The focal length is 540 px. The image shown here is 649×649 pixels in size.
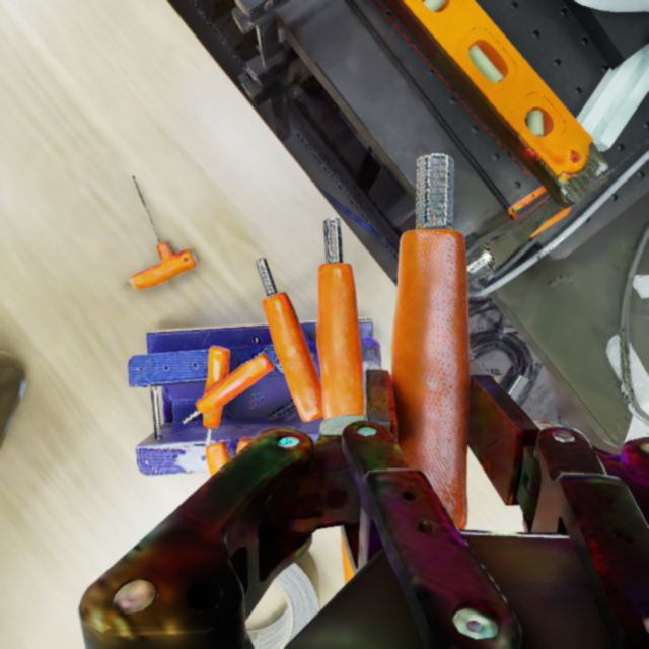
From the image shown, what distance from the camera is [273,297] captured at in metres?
0.29

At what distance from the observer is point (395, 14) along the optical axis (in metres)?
0.38

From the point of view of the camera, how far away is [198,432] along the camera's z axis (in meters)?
0.44

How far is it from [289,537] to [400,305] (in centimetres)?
7.3

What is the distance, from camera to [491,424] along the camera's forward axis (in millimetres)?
149

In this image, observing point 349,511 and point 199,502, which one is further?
point 349,511

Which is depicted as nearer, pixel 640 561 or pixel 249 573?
pixel 640 561

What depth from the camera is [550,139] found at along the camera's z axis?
1.180ft

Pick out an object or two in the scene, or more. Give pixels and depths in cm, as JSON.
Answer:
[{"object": "orange spirit level", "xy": [568, 146], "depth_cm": 35.9}]

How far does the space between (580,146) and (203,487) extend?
13.97 inches

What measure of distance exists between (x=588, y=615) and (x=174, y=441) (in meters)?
0.37

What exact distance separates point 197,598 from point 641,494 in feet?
0.31

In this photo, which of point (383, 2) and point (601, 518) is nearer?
point (601, 518)

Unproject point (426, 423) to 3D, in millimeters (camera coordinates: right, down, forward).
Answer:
(30, 29, 157)

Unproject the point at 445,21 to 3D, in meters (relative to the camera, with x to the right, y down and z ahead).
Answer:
(0.081, -0.203, 0.360)

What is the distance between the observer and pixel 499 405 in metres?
0.15

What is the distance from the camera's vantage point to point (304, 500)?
11.9cm

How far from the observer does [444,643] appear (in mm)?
68
